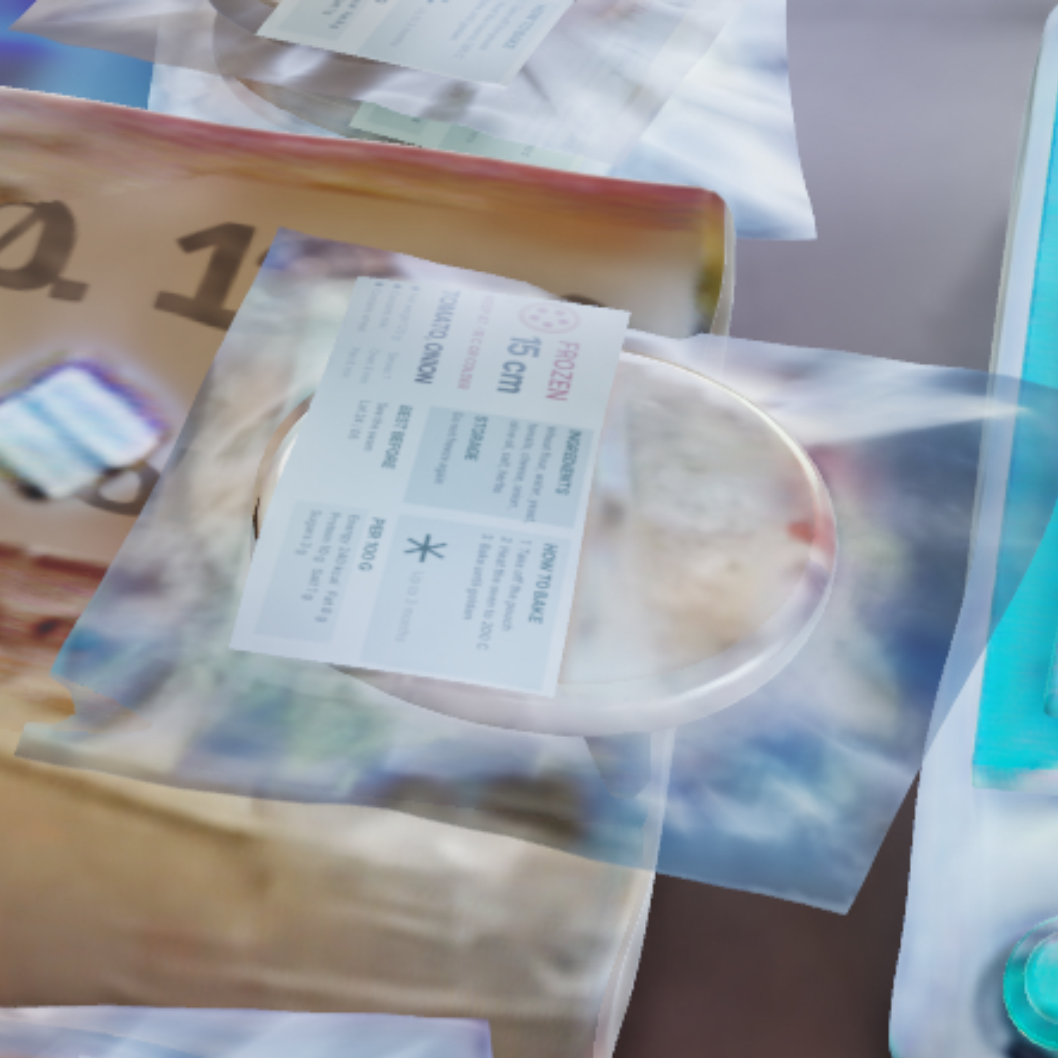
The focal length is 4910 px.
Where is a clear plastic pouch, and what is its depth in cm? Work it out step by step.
Location: (439, 489)
Opposite edges: (152, 493), (976, 661)
Apparent size = sqrt((976 - 152)^2 + (661 - 493)^2) = 841 px
Real size ≈ 19.0 cm
Depth = focal length * real size / apparent size = 4910 * 19.0 / 841 = 110.9 cm
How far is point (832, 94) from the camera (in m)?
1.47
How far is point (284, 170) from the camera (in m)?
1.23
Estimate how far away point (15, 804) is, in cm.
107.0
